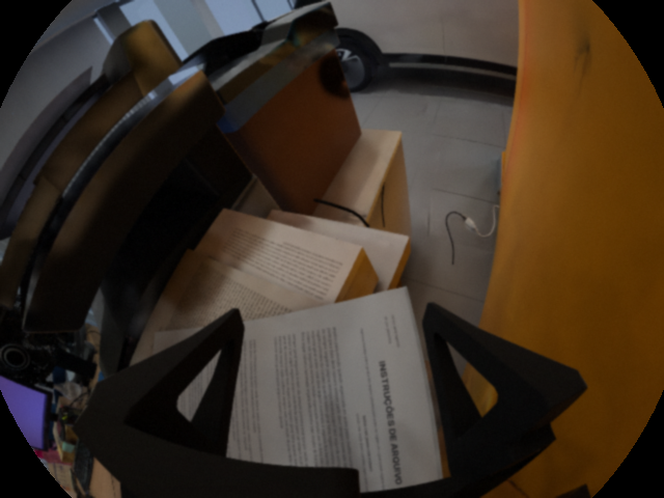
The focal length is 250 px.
**Question:** Now determine: the point at x=238, y=269 or the point at x=203, y=333, which is farther from the camera?
**Answer:** The point at x=238, y=269.

**Question:** Now determine: the point at x=334, y=54 or the point at x=205, y=98, which is farther from the camera?
**Answer:** The point at x=334, y=54.

**Question:** Now determine: the point at x=398, y=272 or the point at x=338, y=293, which is farther from the camera?
**Answer:** The point at x=398, y=272.

**Question:** What's the range from the camera to the point at x=359, y=260? Round it.
**Answer:** Approximately 23cm.

**Question:** how far apart the point at x=359, y=260 and the point at x=398, y=272
Round it.
**Answer:** Approximately 10cm.

